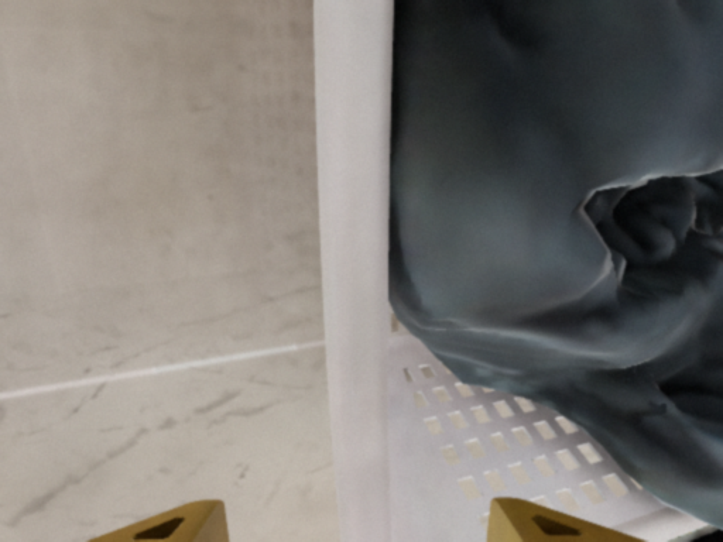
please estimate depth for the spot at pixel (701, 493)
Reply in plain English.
The range from the camera to the spot at pixel (701, 493) is 15.5 centimetres.

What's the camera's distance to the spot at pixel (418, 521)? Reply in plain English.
The estimated depth of the spot at pixel (418, 521) from the camera is 16.1 centimetres.

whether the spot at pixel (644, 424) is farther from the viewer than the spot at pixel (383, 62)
Yes

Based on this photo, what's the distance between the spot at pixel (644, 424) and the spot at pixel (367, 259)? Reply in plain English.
The distance from the spot at pixel (644, 424) to the spot at pixel (367, 259) is 13.0 centimetres.

